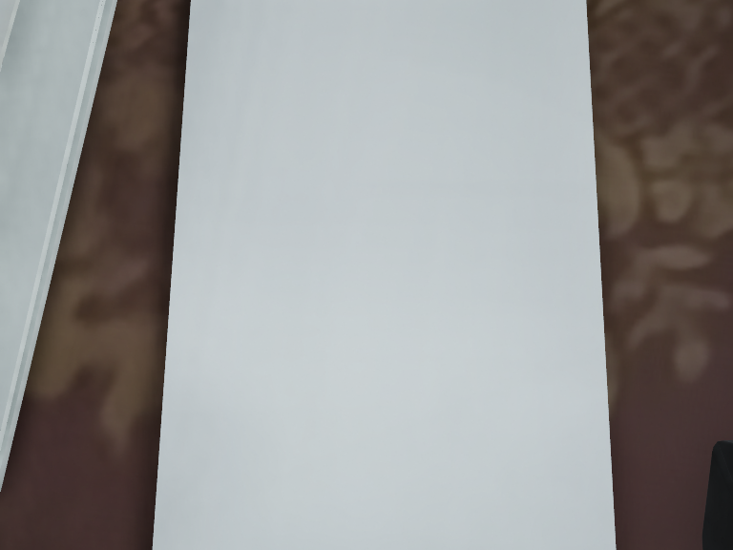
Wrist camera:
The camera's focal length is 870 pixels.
Judging from the image, how far is point (706, 27) from point (8, 96)? (in cm) No need to be exact. Just the number.

15

From the camera, how far is point (39, 247)? (in cm) No need to be exact. Just the number.

17

From this vantage point, how far off is point (468, 422)? (in cm) No need to be exact. Just the number.

17

Depth estimate for point (706, 27), please. (in cm) No need to be exact. Just the number.

19

How far is point (8, 96) from where the picture was taken? (in cm) No need to be exact. Just the number.

18

